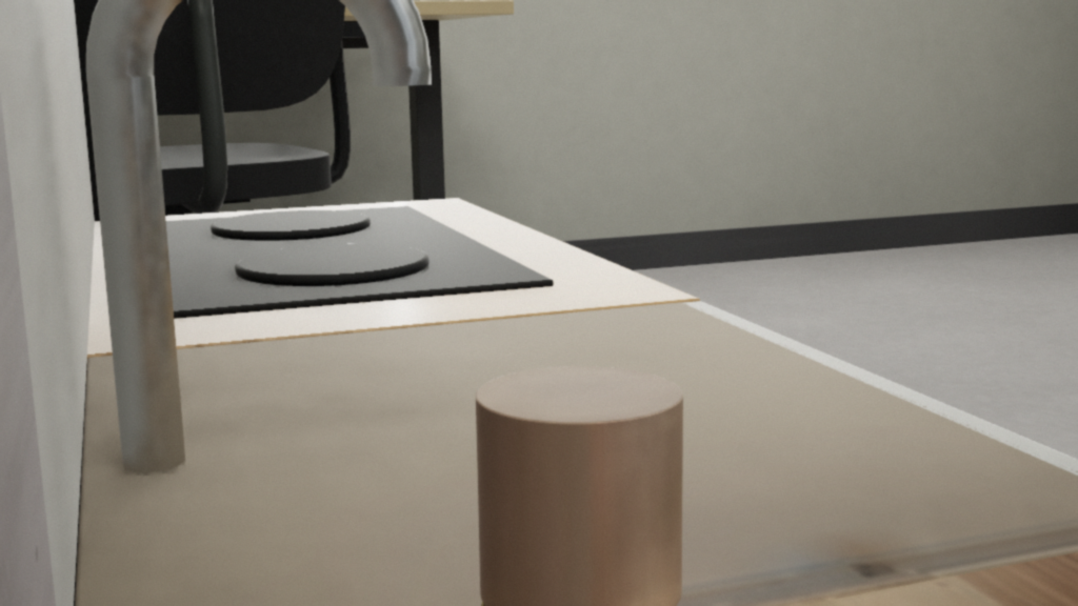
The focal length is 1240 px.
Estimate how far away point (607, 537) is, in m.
0.160
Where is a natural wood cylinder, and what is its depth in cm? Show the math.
Pixel: (580, 512)
Edges: (477, 486), (681, 486)
Apparent span = 681 - 477 = 204 px
Real span: about 2.7 cm
Depth = focal length * real span / apparent span = 1240 * 2.7 / 204 = 16.4 cm
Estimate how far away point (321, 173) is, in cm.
202.1
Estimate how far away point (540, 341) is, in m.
0.448
